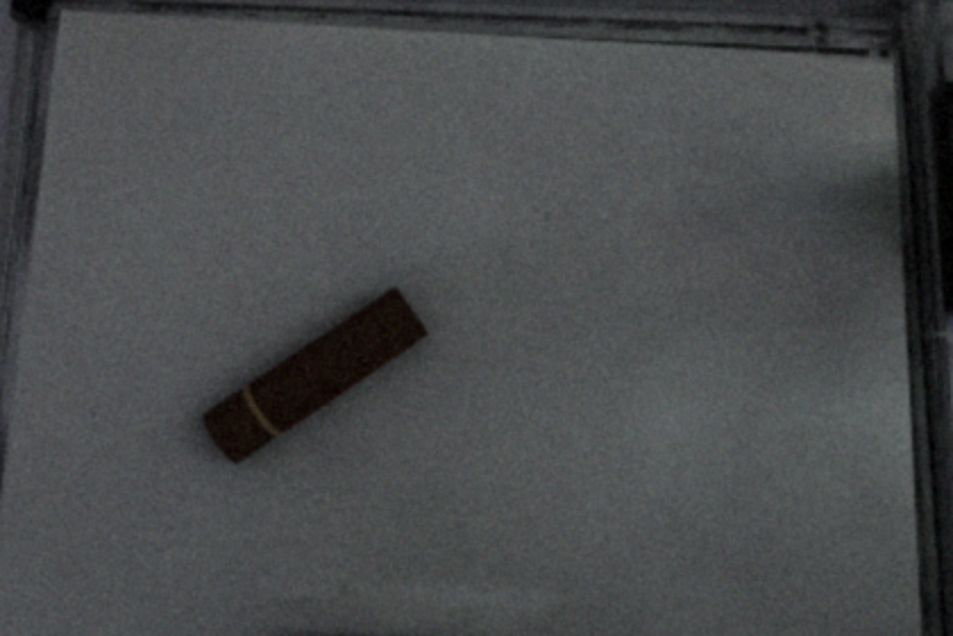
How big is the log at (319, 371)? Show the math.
Physical span ≈ 13.4 cm
Edges: (255, 415), (412, 310)
Apparent span = √((412 - 255)² + (415 - 310)²) = 189 px
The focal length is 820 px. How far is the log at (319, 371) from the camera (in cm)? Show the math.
Distance = focal length · physical span / apparent span = 820 · 13.4 / 189 = 58.1 cm
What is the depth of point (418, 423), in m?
0.639
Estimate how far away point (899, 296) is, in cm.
68.2
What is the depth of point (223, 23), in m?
0.679
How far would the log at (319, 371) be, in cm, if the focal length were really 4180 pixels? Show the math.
Distance = focal length · physical span / apparent span = 4180 · 13.4 / 189 = 296.4 cm
